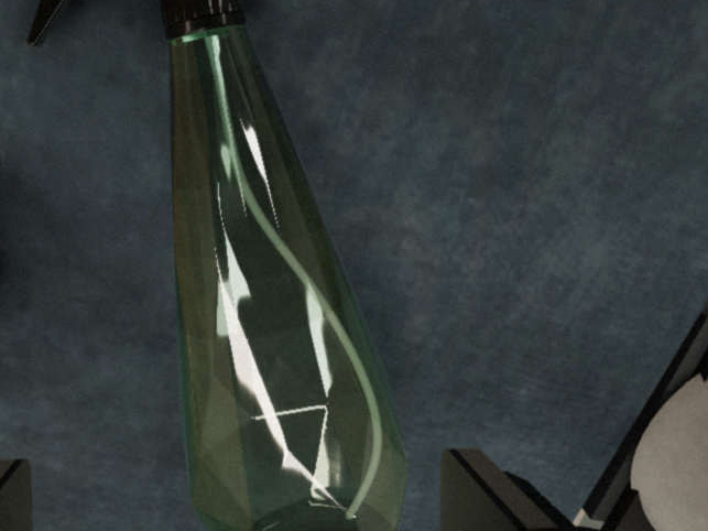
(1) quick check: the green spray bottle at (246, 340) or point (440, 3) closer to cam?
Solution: The green spray bottle at (246, 340)
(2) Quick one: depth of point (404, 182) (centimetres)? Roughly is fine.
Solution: 31cm
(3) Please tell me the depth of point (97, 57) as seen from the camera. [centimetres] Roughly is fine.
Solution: 26cm
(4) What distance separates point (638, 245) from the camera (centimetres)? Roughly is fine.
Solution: 35cm
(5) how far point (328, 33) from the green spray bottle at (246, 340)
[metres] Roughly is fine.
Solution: 0.13m
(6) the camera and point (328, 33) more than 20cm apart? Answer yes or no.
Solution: Yes
